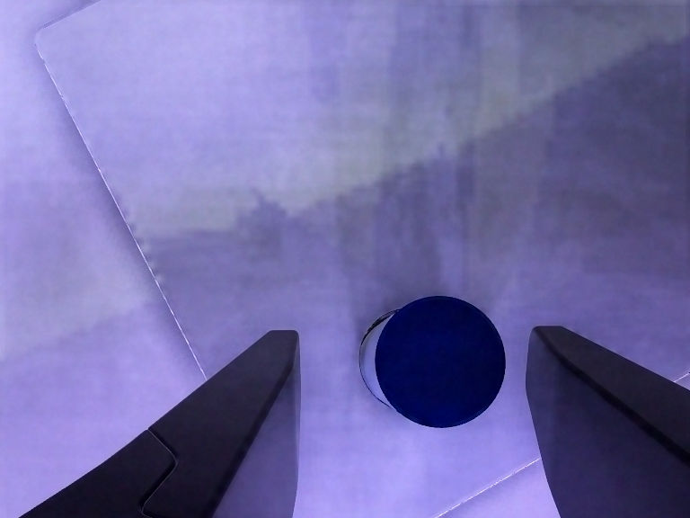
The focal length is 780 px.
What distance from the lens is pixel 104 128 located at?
135mm

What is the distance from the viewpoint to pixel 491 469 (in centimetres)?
12.8

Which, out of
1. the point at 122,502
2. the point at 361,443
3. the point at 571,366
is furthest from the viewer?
the point at 361,443

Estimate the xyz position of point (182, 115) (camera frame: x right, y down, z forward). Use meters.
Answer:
(-0.028, -0.025, 0.135)

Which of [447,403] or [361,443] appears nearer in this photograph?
[447,403]

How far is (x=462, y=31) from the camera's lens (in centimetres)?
13.8

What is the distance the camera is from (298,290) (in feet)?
0.43

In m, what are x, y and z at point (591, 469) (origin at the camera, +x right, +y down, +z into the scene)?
(0.027, 0.023, 0.087)

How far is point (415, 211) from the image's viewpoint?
13.3cm

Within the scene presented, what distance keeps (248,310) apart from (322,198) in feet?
0.07

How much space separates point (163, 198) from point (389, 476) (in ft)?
0.20

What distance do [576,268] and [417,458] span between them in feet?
0.14

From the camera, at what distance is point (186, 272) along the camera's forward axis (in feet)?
0.43

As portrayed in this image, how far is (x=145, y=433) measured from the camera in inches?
2.91

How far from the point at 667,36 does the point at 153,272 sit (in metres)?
0.10

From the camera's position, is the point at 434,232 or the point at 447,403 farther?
the point at 434,232

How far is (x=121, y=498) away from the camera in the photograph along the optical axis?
6.2 centimetres
